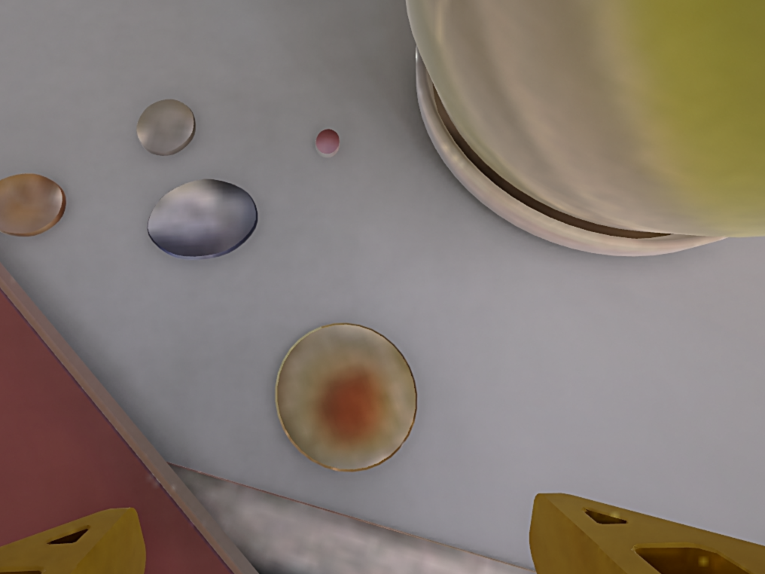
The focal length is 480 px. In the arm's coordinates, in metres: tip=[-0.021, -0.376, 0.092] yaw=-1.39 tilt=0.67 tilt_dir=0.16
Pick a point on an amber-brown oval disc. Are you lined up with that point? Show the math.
Amber-brown oval disc: pixel (33, 193)
Where the gripper would land if lowered straight down: (331, 488)
Offset right in the picture ≈ -0.103 m
Offset up in the picture ≈ 0.104 m
Picture right, in the arm's axes = (cos(yaw), sin(yaw)) = (cos(-1.39), sin(-1.39)) = (0.180, -0.984)
Picture up, in the arm's axes = (-sin(yaw), cos(yaw)) = (0.984, 0.180)
Move = offset right × picture right + offset up × picture up = -0.103 × (0.180, -0.984) + 0.104 × (0.984, 0.180) = (0.084, 0.120) m
Target = tip + move = (-0.021, -0.376) + (0.084, 0.120) = (0.063, -0.256) m
Distance to move = √(0.084² + 0.120²) = 0.146 m
Lined up (within 0.02 m)? 0.146 ≥ 0.02, so no
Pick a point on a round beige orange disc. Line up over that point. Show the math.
Round beige orange disc: pixel (323, 397)
Where the gripper would land if lowered straight down: (331, 488)
Offset right in the picture ≈ -0.001 m
Offset up in the picture ≈ 0.028 m
Picture right, in the arm's axes = (cos(yaw), sin(yaw)) = (cos(-1.39), sin(-1.39)) = (0.180, -0.984)
Picture up, in the arm's axes = (-sin(yaw), cos(yaw)) = (0.984, 0.180)
Move = offset right × picture right + offset up × picture up = -0.001 × (0.180, -0.984) + 0.028 × (0.984, 0.180) = (0.027, 0.006) m
Target = tip + move = (-0.021, -0.376) + (0.027, 0.006) = (0.006, -0.370) m
Distance to move = √(0.027² + 0.006²) = 0.028 m
Lined up already (within 0.02 m)? 0.028 ≥ 0.02, so no
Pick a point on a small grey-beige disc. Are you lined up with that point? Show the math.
Small grey-beige disc: pixel (166, 118)
Where the gripper would land if lowered straight down: (331, 488)
Offset right in the picture ≈ -0.056 m
Offset up in the picture ≈ 0.133 m
Picture right, in the arm's axes = (cos(yaw), sin(yaw)) = (cos(-1.39), sin(-1.39)) = (0.180, -0.984)
Picture up, in the arm's axes = (-sin(yaw), cos(yaw)) = (0.984, 0.180)
Move = offset right × picture right + offset up × picture up = -0.056 × (0.180, -0.984) + 0.133 × (0.984, 0.180) = (0.121, 0.079) m
Target = tip + move = (-0.021, -0.376) + (0.121, 0.079) = (0.100, -0.297) m
Distance to move = √(0.121² + 0.079²) = 0.145 m
Lined up (within 0.02 m)? 0.145 ≥ 0.02, so no
